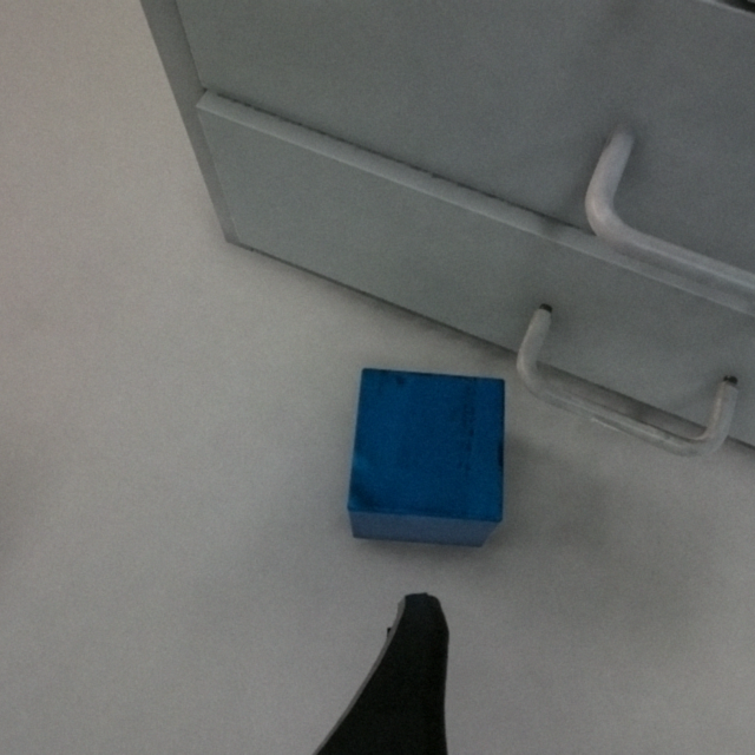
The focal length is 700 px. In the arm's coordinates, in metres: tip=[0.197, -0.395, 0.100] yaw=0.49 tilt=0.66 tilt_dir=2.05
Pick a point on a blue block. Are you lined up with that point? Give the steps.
Blue block: pixel (417, 438)
Where the gripper would land if lowered straight down: (511, 663)
Offset right in the picture: about -0.037 m
Offset up in the picture: about 0.065 m
Picture right, in the arm's axes = (cos(yaw), sin(yaw)) = (cos(0.49), sin(0.49)) = (0.882, 0.471)
Picture up, in the arm's axes = (-sin(yaw), cos(yaw)) = (-0.471, 0.882)
Move = offset right * picture right + offset up * picture up = -0.037 * (0.882, 0.471) + 0.065 * (-0.471, 0.882) = (-0.063, 0.040) m
Target = tip + move = (0.197, -0.395) + (-0.063, 0.040) = (0.134, -0.355) m
Distance to move = sqrt((-0.063)^2 + 0.040^2) = 0.075 m
Lined up (within 0.02 m)? 0.075 >= 0.02, so no
